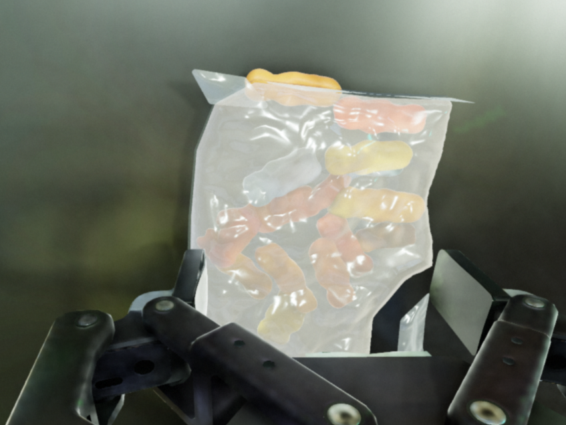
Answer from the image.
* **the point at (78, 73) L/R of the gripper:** Left
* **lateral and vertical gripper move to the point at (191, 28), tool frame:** 4.5 cm to the left and 8.1 cm up
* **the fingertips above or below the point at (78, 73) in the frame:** Below
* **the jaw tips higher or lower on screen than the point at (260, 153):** Lower
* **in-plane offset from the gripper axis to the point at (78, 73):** 8.4 cm to the left and 6.8 cm up
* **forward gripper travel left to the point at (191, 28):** 0.9 cm
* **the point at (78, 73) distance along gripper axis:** 0.8 cm
